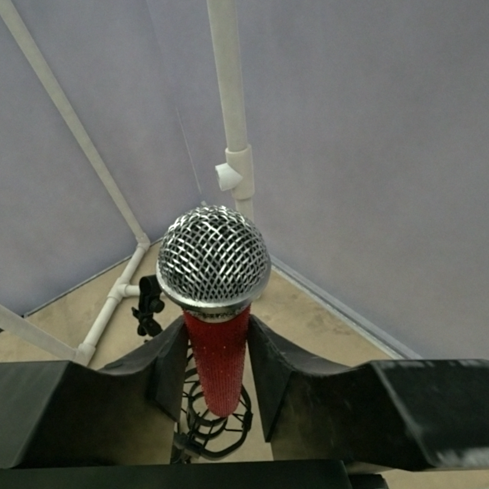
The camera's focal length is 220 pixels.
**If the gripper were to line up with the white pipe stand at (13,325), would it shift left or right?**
Left.

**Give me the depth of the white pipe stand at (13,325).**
344 mm.

